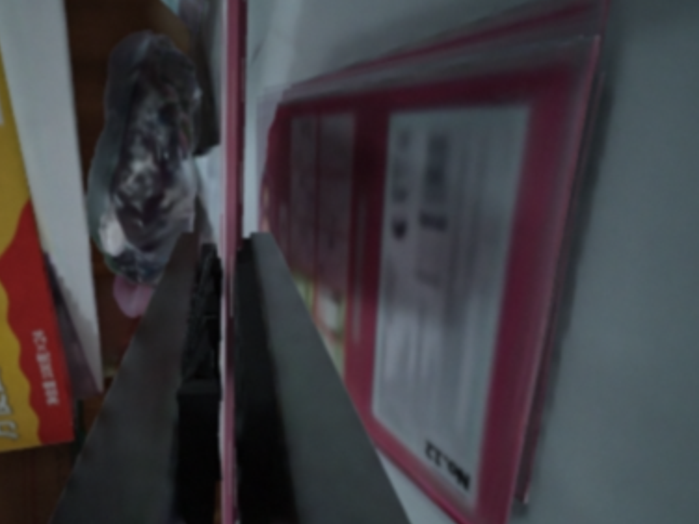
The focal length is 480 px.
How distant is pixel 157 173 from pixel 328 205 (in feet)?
0.65

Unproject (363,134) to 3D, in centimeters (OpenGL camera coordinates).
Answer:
(0.2, 4.6, -18.7)

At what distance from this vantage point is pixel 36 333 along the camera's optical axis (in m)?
0.37

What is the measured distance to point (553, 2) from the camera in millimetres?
136

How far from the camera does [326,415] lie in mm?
39

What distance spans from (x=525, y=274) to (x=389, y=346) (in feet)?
0.21

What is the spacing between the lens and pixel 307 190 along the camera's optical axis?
228 millimetres

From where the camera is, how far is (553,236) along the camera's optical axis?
0.417 feet

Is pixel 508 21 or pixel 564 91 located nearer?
pixel 564 91

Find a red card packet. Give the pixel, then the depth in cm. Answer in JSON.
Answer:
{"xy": [387, 216], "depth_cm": 17.8}

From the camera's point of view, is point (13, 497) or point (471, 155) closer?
point (471, 155)

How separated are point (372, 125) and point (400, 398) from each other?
0.10 m

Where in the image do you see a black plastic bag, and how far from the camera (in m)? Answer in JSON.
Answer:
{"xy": [149, 104], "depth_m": 0.339}

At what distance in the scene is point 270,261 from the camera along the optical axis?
71 mm

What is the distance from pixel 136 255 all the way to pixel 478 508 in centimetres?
35.0

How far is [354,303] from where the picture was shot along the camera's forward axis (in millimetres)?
202

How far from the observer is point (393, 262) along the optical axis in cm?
17.8

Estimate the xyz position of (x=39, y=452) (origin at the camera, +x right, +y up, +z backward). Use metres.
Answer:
(-0.364, -0.228, -0.476)

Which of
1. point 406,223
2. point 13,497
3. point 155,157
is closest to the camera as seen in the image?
point 406,223
